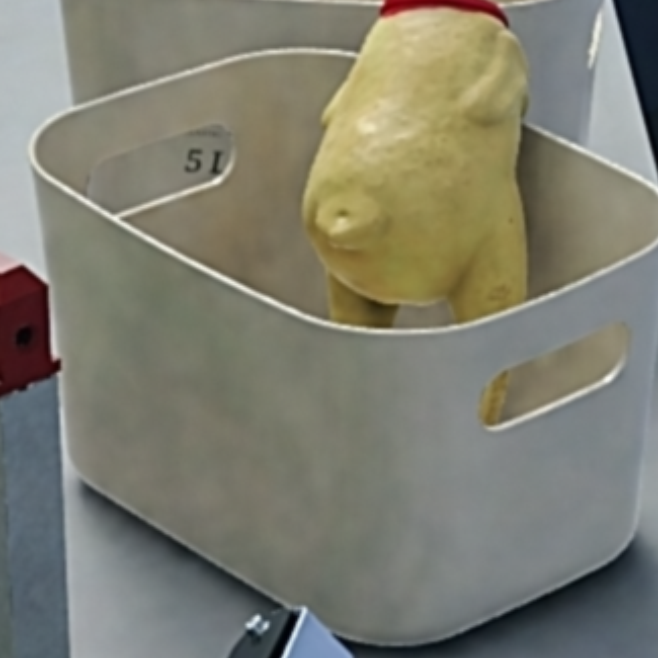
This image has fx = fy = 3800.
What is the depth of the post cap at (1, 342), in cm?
127.6
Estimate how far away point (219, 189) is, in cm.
160.2
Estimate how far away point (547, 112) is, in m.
1.679
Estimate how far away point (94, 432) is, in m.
1.528
